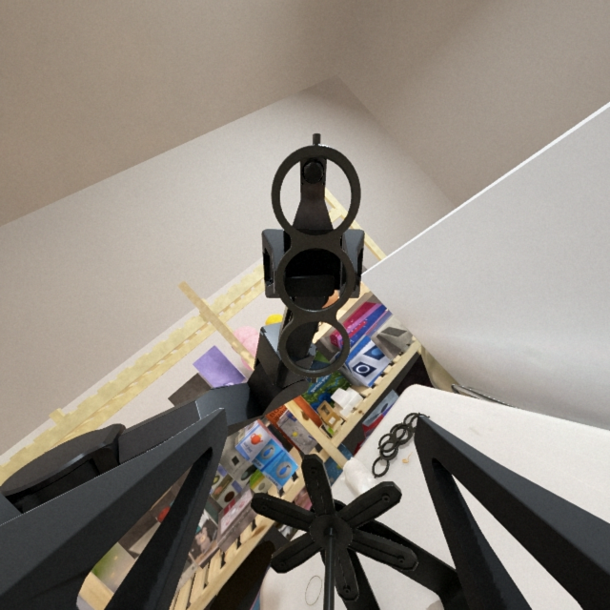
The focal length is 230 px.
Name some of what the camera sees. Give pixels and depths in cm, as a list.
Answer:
- blue box [278,476]: 103.1 cm
- purple box [216,376]: 104.0 cm
- black star-shaped rack [353,522]: 33.1 cm

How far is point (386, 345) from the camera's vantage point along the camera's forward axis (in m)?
1.247

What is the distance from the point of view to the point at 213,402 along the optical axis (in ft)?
1.439

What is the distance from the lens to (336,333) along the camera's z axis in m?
1.229

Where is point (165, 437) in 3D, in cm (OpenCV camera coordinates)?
(-23.2, 22.1, 37.5)

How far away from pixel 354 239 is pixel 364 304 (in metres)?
1.166

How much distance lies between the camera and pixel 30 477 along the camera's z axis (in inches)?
12.23

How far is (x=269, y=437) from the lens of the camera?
3.339 feet

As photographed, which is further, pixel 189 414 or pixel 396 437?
pixel 396 437

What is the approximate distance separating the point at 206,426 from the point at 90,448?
0.423 metres

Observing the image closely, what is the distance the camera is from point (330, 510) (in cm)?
33.3

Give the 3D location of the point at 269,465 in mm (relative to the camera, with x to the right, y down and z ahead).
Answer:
(-159, 716, 1007)

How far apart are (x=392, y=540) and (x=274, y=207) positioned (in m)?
0.483

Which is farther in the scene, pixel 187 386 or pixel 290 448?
pixel 290 448

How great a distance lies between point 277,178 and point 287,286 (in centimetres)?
11.5

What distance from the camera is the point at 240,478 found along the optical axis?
114.6cm

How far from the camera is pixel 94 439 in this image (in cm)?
36.4

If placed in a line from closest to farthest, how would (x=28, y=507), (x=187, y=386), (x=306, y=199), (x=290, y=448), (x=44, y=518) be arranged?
(x=44, y=518), (x=306, y=199), (x=28, y=507), (x=187, y=386), (x=290, y=448)
